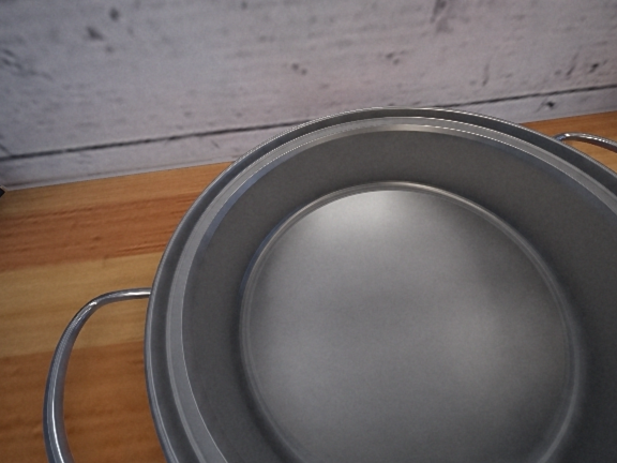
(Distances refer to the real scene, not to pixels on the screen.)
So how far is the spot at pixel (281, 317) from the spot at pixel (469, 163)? 7.6 cm
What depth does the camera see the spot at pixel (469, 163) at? 8.4 cm
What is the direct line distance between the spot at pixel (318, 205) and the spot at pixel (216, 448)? 7.6 cm
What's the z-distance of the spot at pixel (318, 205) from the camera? 10.4 cm
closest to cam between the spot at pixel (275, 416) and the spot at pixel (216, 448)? the spot at pixel (216, 448)
